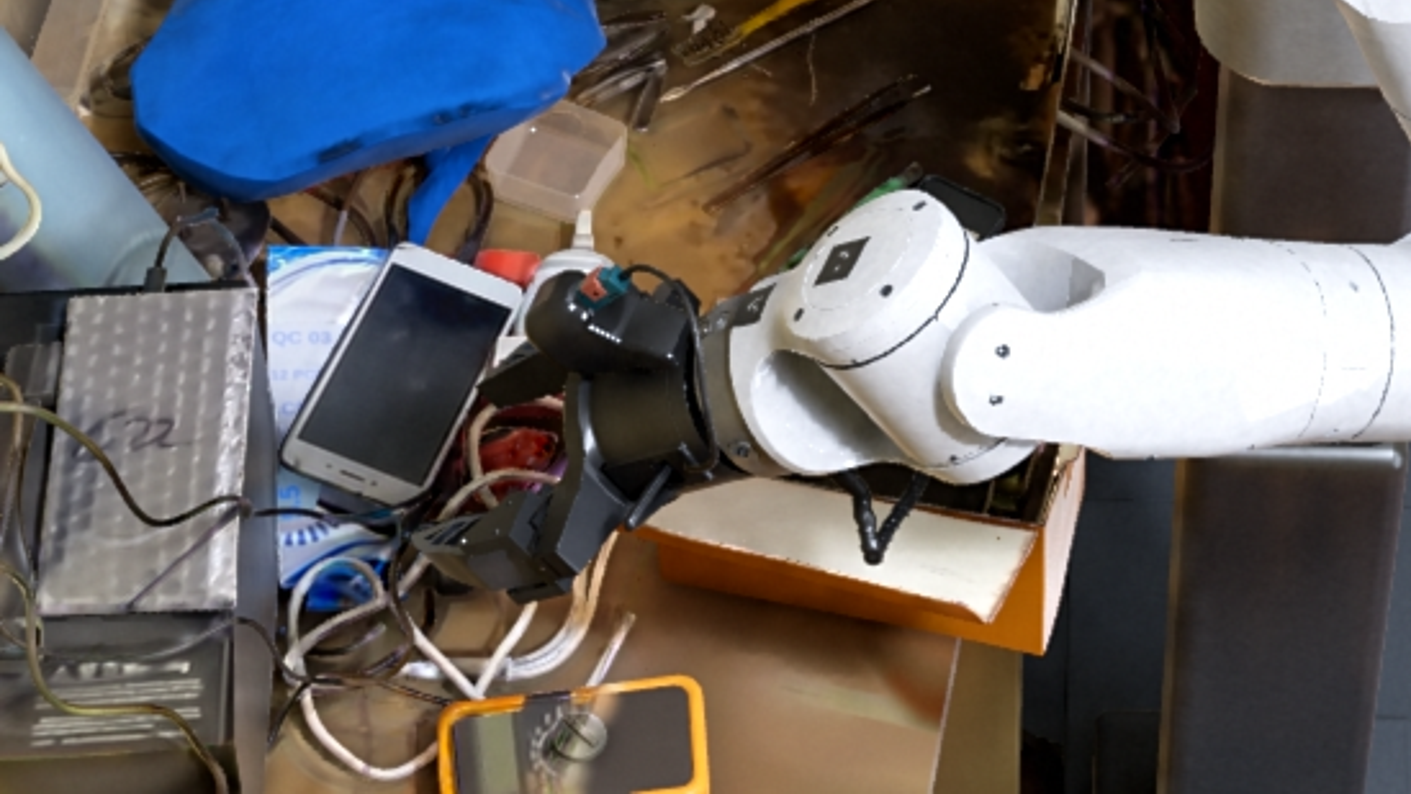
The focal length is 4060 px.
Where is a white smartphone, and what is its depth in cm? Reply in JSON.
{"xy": [376, 430], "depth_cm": 199.5}
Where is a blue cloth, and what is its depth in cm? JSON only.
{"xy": [250, 73], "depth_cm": 207.9}
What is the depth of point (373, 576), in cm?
193.5
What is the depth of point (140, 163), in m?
2.139
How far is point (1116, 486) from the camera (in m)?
2.855
